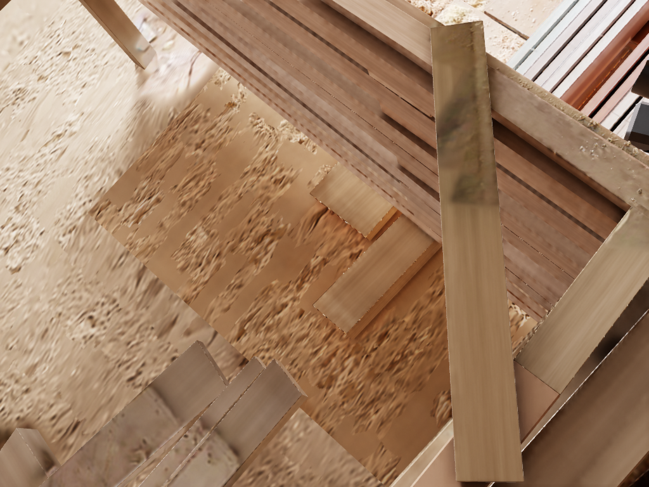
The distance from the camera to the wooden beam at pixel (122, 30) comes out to 202.7 cm.
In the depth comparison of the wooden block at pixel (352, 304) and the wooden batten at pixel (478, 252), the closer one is the wooden batten.
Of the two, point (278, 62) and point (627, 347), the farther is point (278, 62).
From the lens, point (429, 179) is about 87.5 cm away.
